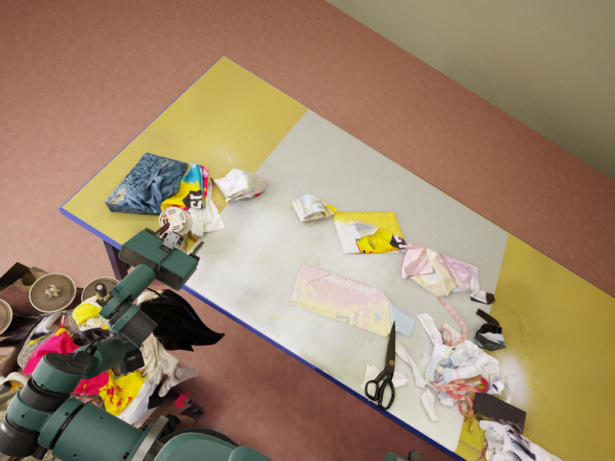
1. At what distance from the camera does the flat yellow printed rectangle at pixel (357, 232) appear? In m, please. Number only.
1.54
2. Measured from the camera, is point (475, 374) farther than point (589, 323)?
No.
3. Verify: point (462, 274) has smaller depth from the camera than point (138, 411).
No.
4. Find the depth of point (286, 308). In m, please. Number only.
1.35
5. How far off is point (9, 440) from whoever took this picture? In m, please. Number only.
0.69
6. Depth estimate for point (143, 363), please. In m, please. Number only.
1.06
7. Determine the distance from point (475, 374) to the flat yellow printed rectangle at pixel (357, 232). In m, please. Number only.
0.62
